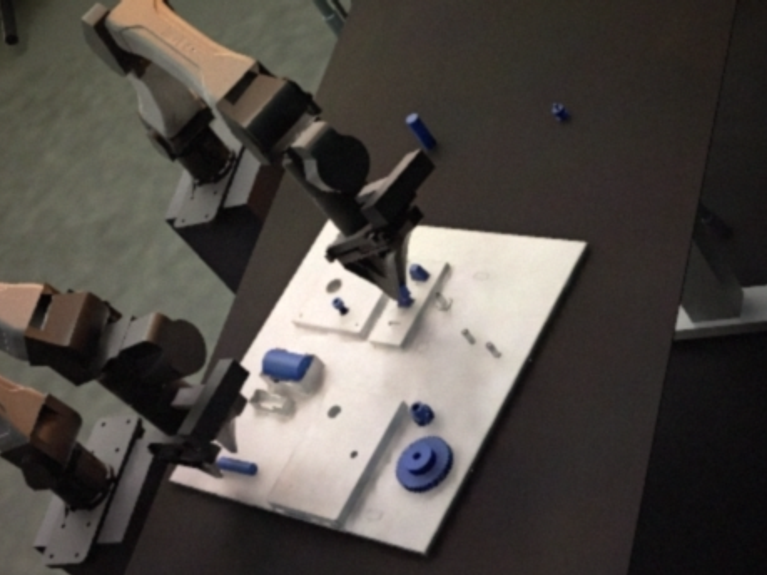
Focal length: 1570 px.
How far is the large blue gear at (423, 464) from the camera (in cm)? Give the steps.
Real size: about 6.1 cm
Endpoints: (399, 481), (449, 448)
Size in pixels = sqrt((449 - 399)^2 + (481 - 448)^2) = 60 px
Depth = focal length * real size / size in pixels = 1570 * 6.1 / 60 = 159.6 cm
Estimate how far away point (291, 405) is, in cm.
174.9
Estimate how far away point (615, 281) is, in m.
1.628
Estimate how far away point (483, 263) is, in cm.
173.7
